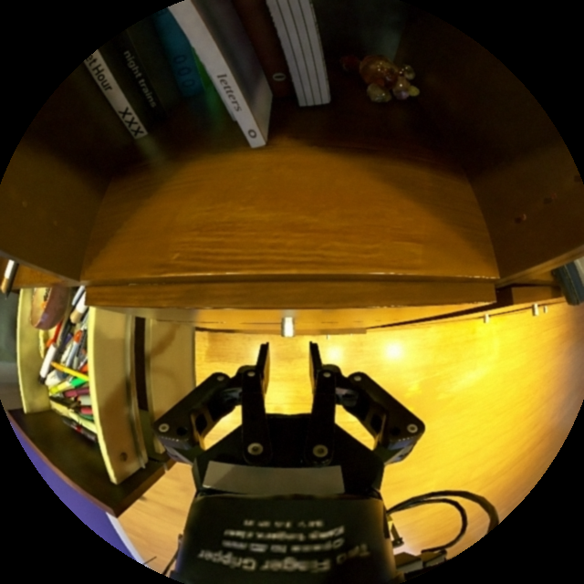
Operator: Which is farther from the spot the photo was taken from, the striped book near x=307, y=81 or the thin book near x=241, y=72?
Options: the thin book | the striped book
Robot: the striped book
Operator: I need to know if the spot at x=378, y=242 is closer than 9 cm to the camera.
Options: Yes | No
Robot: No
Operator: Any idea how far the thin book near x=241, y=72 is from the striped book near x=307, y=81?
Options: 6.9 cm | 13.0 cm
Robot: 6.9 cm
